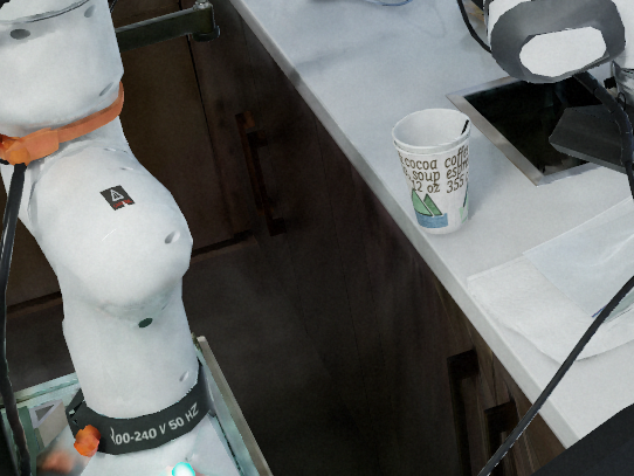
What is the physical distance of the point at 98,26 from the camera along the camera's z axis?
103.8 centimetres

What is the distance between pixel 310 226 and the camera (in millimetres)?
2299

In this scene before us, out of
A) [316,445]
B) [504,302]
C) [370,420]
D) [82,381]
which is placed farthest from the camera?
[316,445]

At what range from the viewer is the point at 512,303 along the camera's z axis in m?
1.369

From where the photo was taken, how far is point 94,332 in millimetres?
1141

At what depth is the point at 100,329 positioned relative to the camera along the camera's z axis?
1.135 meters

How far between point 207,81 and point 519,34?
1.899 m

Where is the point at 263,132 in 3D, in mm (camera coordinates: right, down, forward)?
(-97, -191, 2417)

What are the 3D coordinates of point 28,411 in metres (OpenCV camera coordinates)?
(-0.321, 0.193, 1.480)

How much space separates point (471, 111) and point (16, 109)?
2.725 feet

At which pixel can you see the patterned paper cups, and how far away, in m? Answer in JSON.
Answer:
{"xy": [432, 197], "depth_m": 1.477}

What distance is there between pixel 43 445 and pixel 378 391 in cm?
78.3

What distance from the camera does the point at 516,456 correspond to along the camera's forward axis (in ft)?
4.744

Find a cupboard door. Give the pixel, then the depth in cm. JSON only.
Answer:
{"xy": [307, 233], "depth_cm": 235.7}

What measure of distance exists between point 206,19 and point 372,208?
36.0 centimetres

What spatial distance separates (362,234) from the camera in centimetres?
189.9

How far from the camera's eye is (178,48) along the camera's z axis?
2.861m

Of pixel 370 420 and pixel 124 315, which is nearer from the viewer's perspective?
pixel 124 315

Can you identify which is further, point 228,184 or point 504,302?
point 228,184
